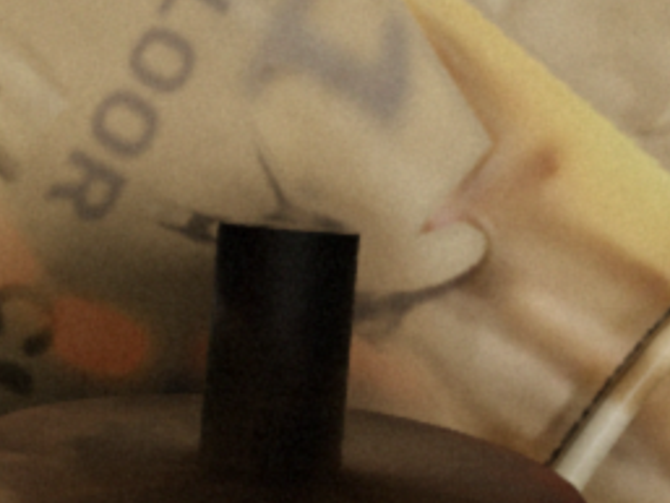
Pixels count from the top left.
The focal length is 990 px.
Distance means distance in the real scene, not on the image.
Operator: Distance between the spot at [84, 360] and the spot at [465, 397] please
Robot: 50 mm.
Operator: Is the gap between the camera and the spot at [457, 407] smaller than 230 mm? Write 1 for yes and 0 for no.
Robot: 1
Operator: Verify: the spot at [204, 465] has smaller depth from the camera than the spot at [84, 360]. Write 1 for yes and 0 for no.
Robot: 1
Operator: Give me the depth of the spot at [248, 483].
Robot: 91 mm.
Operator: What's the camera's distance to the spot at [587, 66]?
Robot: 129 mm.
Operator: Distance from the spot at [204, 465] to the spot at [587, 66]?
Robot: 72 mm.
Operator: Let me know the depth of the spot at [551, 360].
Robot: 132 mm.
